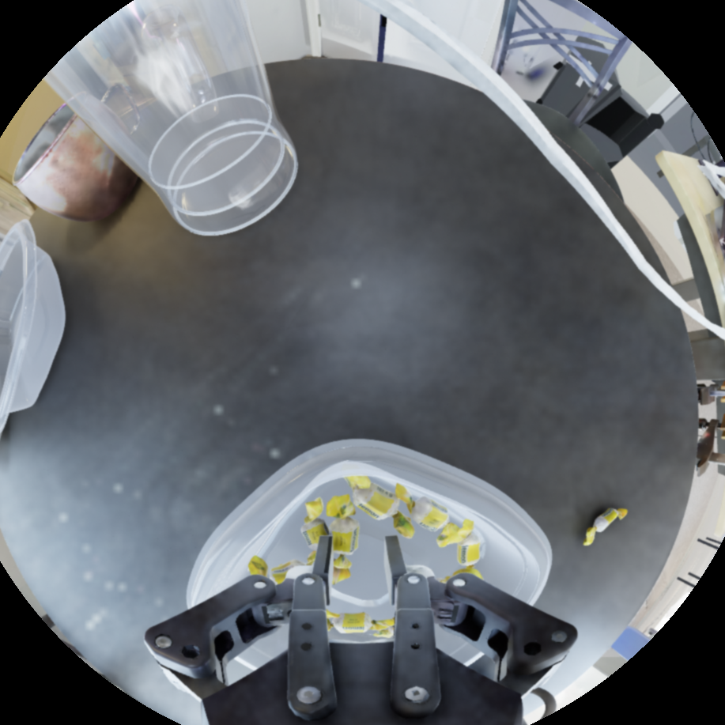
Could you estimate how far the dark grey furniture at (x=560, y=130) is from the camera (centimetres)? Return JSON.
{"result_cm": 49.1}
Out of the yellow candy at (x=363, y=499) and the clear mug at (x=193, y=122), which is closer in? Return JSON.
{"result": "clear mug"}
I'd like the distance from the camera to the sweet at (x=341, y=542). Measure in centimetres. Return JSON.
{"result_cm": 13.7}
